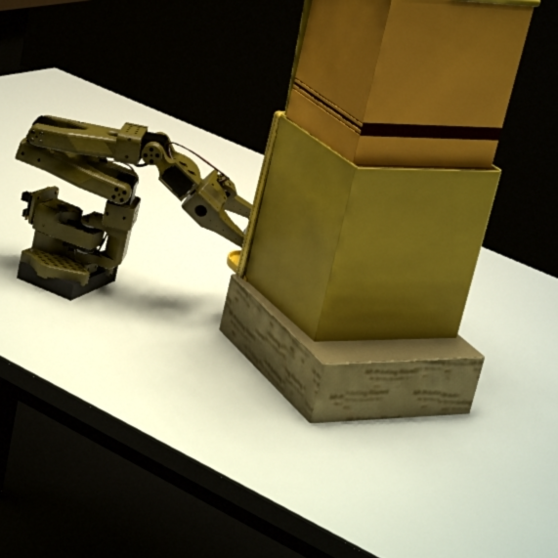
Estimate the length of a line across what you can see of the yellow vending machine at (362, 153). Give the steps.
Physical size ~ 26.0 cm
Edges: (270, 129), (496, 189)
Apparent size = sqrt((496 - 270)**2 + (189 - 129)**2) = 234 px
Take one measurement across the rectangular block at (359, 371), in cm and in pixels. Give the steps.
Physical size ~ 29.5 cm
Edges: (223, 335), (471, 402)
Apparent size = sqrt((471 - 223)**2 + (402 - 335)**2) = 257 px
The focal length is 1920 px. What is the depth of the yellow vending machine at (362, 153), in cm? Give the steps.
Depth = focal length * physical size / apparent size = 1920 * 26.0 / 234 = 213.3 cm
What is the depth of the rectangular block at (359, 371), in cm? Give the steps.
Depth = focal length * physical size / apparent size = 1920 * 29.5 / 257 = 220.4 cm
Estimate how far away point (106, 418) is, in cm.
200.6
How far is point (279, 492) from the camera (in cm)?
191.2
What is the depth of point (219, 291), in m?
2.373
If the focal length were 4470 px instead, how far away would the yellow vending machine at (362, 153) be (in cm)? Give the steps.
Depth = focal length * physical size / apparent size = 4470 * 26.0 / 234 = 496.7 cm
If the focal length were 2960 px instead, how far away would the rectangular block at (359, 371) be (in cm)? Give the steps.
Depth = focal length * physical size / apparent size = 2960 * 29.5 / 257 = 339.8 cm
